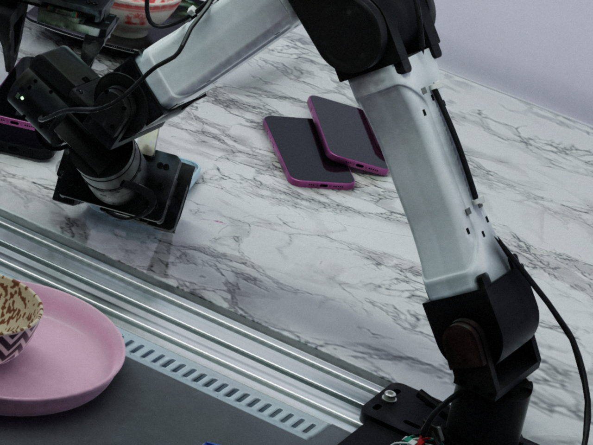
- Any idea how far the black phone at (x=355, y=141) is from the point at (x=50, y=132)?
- I get 0.48 meters.
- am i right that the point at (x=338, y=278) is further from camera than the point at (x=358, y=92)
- Yes
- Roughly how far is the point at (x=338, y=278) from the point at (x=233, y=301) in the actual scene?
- 0.13 meters
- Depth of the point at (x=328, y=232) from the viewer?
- Roughly 2.25 meters.
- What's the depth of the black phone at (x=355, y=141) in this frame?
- Its depth is about 2.42 meters.
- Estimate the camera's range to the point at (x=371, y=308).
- It's 2.12 meters away.
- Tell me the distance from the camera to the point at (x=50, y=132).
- The depth is 2.03 meters.
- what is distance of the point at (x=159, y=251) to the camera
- That's 2.15 meters.
